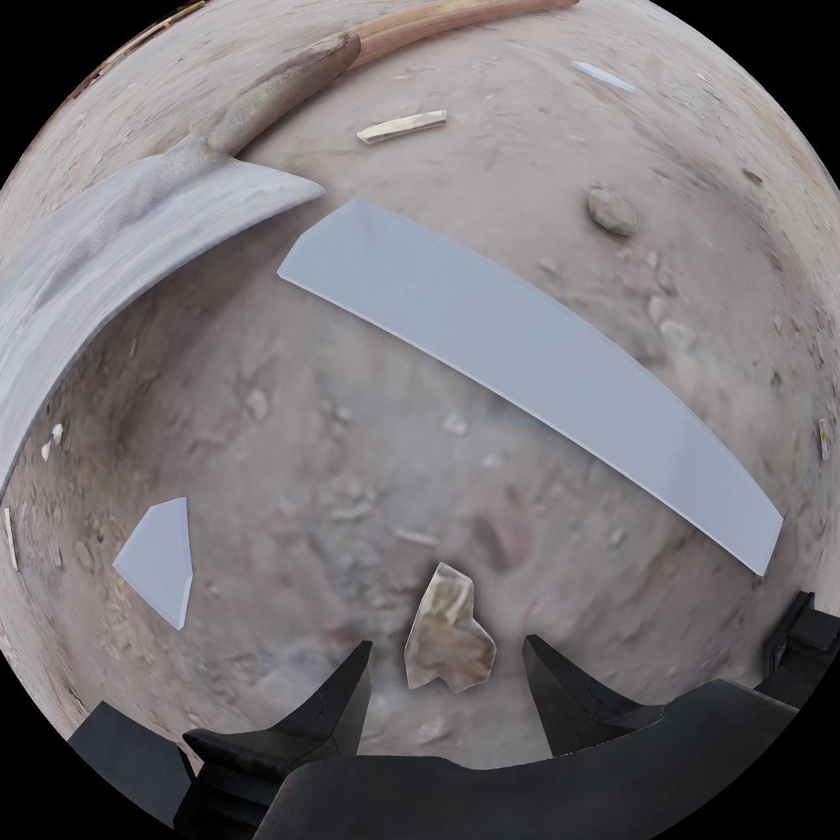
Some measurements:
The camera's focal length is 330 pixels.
1. Is the pebble located at the right of the gripper, in this picture?
yep
2. Is point (252,135) located at the right of the gripper, in this picture?
nope
3. Is the long blue-grey strip located at (375,283) located at the right of the gripper, in this picture?
nope
